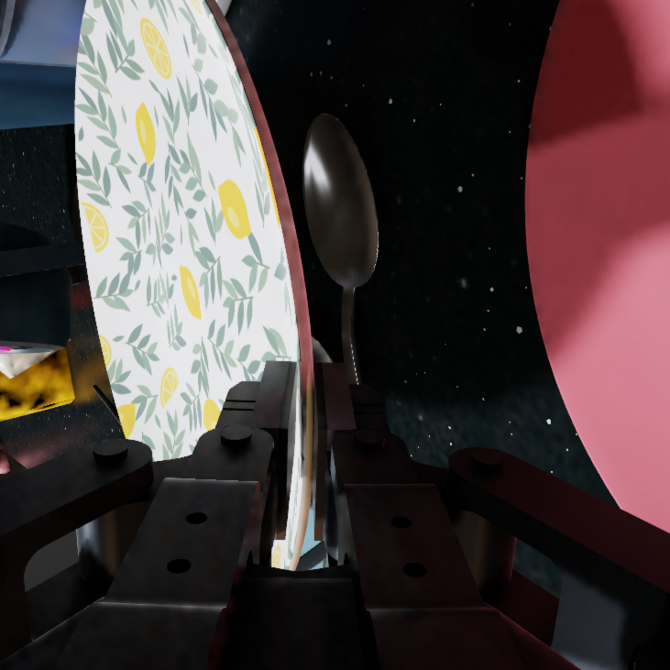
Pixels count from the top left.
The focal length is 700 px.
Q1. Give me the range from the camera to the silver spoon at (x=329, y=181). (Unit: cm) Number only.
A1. 27.7

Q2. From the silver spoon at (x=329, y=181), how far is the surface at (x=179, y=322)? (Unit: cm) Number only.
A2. 8.1

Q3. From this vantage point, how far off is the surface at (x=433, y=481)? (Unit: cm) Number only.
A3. 11.2

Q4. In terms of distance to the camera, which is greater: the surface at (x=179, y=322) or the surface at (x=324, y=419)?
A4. surface at (x=179, y=322)

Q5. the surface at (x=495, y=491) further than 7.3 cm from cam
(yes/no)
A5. yes

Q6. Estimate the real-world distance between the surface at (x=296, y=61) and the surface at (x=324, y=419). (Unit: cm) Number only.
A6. 20.7

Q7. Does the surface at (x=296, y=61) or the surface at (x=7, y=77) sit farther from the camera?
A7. surface at (x=7, y=77)

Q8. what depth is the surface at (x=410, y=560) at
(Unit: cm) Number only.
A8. 7.6

